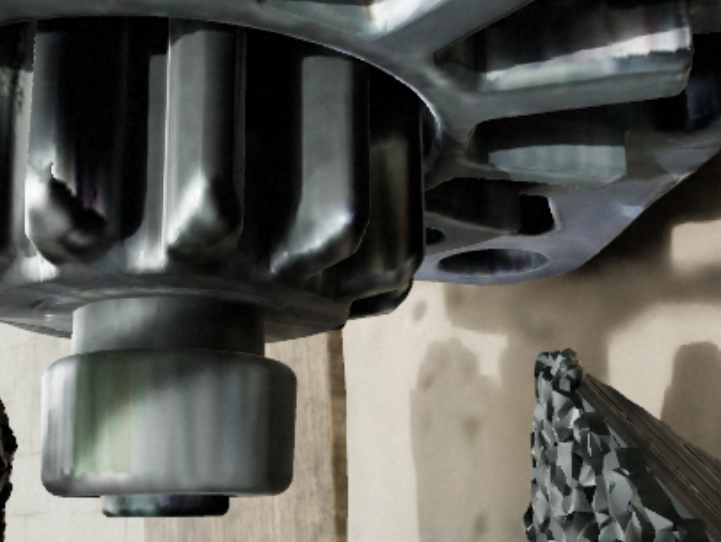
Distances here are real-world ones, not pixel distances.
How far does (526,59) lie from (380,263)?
0.064 feet

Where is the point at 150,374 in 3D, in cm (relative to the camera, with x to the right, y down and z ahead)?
(-1.6, 0.8, 7.0)

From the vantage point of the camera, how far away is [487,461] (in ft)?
0.53

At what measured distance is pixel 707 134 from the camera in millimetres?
97

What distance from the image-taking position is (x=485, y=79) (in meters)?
0.07

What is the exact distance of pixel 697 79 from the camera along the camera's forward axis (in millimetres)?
96

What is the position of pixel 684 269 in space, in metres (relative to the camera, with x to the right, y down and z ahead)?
(0.046, 0.000, 0.137)

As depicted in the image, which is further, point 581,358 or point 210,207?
point 581,358

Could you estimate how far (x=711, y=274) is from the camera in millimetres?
134

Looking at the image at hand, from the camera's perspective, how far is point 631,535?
0.07 meters

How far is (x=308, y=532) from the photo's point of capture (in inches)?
22.44

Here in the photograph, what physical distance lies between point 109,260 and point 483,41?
0.109 ft

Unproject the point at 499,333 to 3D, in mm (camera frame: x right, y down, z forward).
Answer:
(24, 11, 164)

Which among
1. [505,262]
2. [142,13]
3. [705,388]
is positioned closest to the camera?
[142,13]

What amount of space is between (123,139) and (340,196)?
1.6cm

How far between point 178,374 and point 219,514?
14 mm

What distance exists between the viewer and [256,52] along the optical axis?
7.4 cm

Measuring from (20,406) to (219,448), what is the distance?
6.182 ft

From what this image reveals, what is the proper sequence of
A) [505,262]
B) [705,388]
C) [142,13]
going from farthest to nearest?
[505,262], [705,388], [142,13]

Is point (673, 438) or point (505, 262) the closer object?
point (673, 438)

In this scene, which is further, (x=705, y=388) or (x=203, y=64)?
(x=705, y=388)

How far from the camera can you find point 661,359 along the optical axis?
13.8 cm

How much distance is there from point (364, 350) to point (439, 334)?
0.02 m
